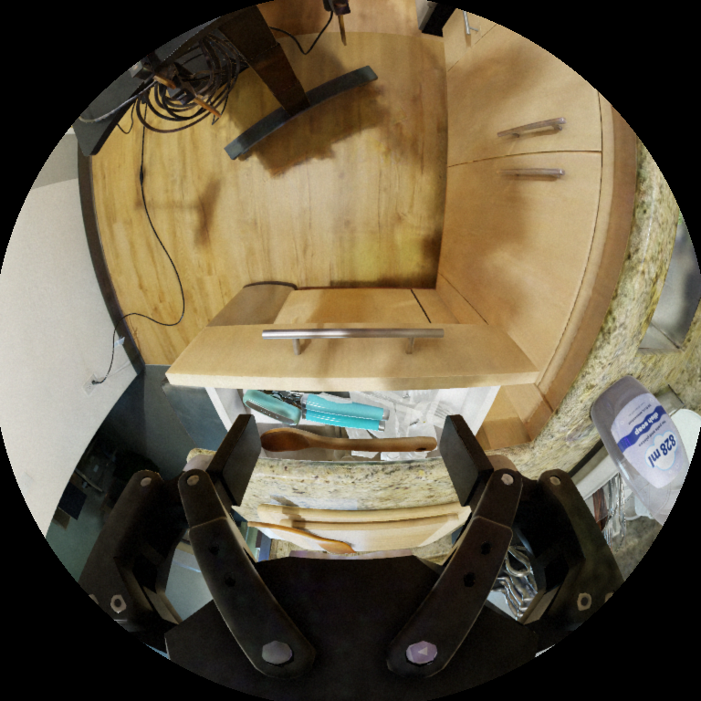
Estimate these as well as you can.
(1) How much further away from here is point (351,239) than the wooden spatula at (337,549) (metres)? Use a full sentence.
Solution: The distance from the camera to point (351,239) exceeds that to the wooden spatula at (337,549) by 0.468m.
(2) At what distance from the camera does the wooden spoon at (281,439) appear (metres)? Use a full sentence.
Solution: The depth at the wooden spoon at (281,439) is 0.424m.
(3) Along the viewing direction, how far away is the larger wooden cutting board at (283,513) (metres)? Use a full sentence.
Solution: Looking through the camera, the larger wooden cutting board at (283,513) is about 0.354m away.
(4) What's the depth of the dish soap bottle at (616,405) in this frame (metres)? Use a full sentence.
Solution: From where the picture was taken, the dish soap bottle at (616,405) is about 0.181m away.
